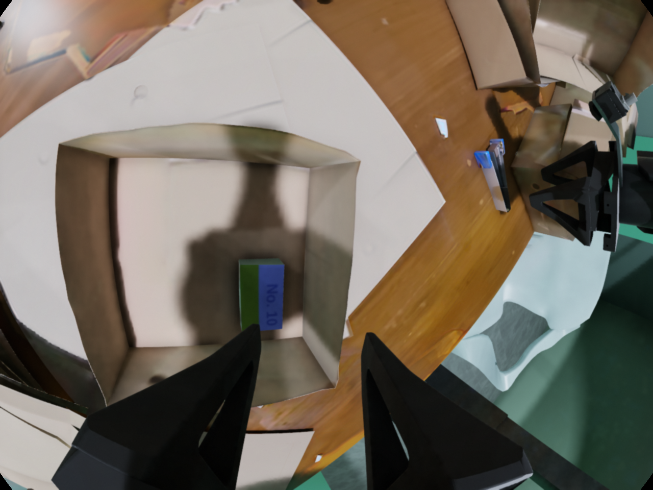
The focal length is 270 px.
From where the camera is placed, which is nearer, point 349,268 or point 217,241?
point 349,268

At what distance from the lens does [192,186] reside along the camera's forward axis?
0.552ft

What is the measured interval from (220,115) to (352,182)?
10.5 cm

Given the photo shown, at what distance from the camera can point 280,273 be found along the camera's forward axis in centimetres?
19.1

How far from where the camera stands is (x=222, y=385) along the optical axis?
0.203 feet

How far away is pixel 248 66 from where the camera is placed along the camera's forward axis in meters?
0.160

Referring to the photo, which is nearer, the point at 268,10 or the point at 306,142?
the point at 306,142

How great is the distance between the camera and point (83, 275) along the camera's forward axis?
110mm

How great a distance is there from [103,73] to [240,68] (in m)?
0.102

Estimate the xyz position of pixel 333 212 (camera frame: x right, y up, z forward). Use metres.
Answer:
(0.004, 0.020, 0.168)

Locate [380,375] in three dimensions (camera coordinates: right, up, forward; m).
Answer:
(0.017, -0.040, 0.076)

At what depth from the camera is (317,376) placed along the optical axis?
0.183 metres

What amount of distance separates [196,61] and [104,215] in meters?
0.121

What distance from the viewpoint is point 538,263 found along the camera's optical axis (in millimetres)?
825

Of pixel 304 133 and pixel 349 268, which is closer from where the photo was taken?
pixel 349 268

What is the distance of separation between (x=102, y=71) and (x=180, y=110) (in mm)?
72

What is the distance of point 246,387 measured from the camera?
87 millimetres
